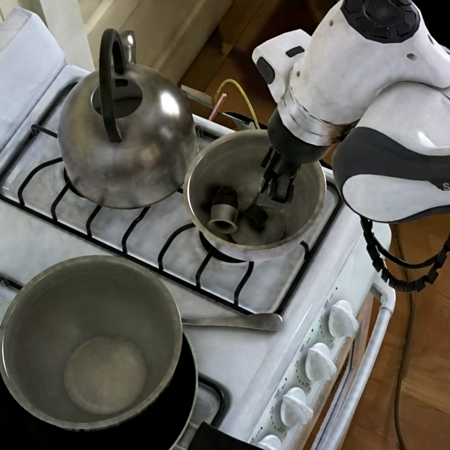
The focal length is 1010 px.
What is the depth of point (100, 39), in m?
2.151
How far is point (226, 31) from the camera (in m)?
2.708
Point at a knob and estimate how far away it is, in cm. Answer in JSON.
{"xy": [291, 402], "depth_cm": 128.0}
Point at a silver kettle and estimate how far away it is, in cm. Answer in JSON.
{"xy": [119, 122], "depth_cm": 129.4}
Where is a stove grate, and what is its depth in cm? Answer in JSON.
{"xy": [224, 302], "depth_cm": 132.3}
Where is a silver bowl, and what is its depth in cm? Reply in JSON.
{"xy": [108, 358], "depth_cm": 127.1}
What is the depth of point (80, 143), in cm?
131.2
